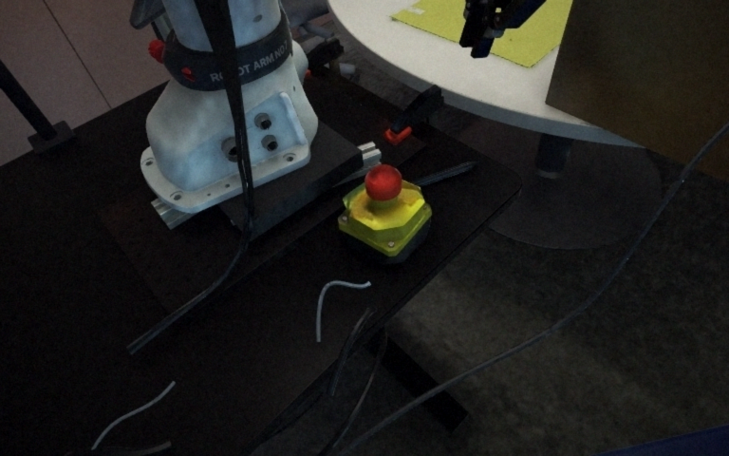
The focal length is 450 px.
Measure the stop button at pixel (391,218) to point (233,18), straight line. (in inches)
Answer:
9.5 in
Which object has the greater depth, the stop button at pixel (391,218) or point (400,325)?
Answer:
Point (400,325)
Point (380,119) and point (466,379): how much farther off is the second one, in inches?
Answer:
20.8 in
Determine whether point (233,18) or point (279,435) is closer to the camera.
Answer:
Point (233,18)
Has point (595,275) got more than 28 in of space between it and the camera?
Answer:
Yep
